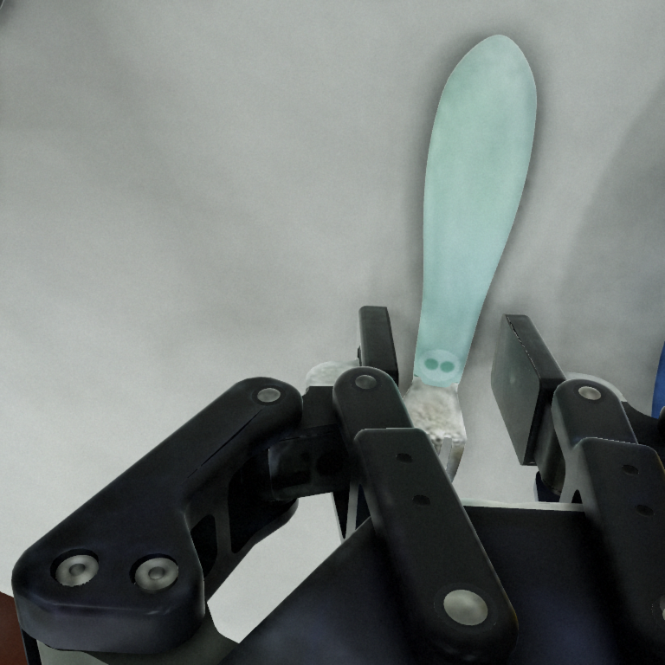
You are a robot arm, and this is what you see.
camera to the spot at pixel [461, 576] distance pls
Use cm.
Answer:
7.7cm
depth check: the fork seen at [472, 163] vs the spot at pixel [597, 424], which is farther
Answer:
the fork seen at [472, 163]
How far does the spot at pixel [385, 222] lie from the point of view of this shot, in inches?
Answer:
6.4in
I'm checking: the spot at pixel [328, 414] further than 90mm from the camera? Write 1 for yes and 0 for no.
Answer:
1
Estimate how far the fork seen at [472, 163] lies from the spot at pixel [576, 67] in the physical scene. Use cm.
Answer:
2.8cm
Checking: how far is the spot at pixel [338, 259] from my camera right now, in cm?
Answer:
17.2cm
